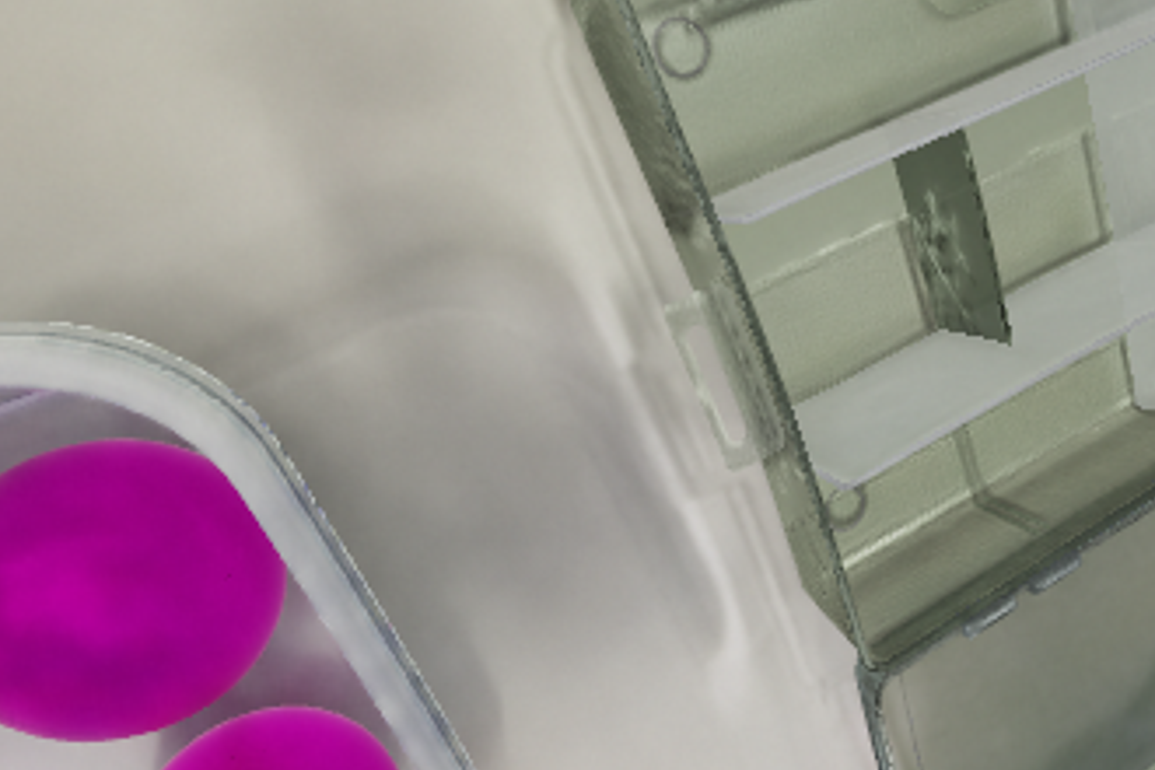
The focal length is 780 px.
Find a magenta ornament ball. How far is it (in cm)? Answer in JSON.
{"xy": [131, 544], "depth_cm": 13.4}
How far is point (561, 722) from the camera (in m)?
0.23
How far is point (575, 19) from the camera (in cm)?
18.9
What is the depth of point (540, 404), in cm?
20.7
